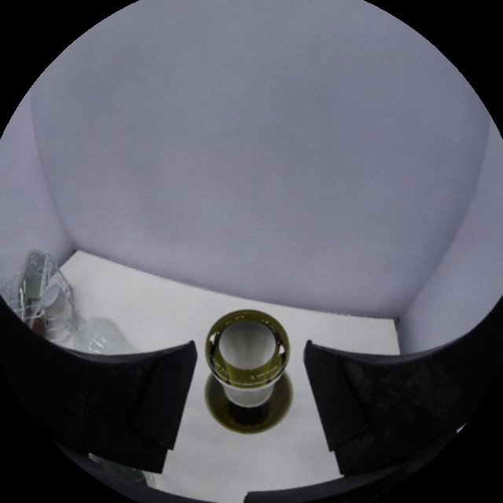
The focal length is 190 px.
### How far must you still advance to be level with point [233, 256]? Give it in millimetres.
Around 266 mm forward.

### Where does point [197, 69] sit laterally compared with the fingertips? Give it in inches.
About 2.9 in to the left, I think.

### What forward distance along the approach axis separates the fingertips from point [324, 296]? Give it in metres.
Still 0.242 m.

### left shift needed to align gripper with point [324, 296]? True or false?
false

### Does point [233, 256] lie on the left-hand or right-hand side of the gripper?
Left!

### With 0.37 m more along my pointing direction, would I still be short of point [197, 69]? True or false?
false

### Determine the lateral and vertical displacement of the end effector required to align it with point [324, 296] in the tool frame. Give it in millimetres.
It's 156 mm to the right and 148 mm down in the gripper's frame.

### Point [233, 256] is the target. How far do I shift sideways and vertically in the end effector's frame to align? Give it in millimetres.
The sideways and vertical offset from the gripper's axis to point [233, 256] is 35 mm to the left and 64 mm down.

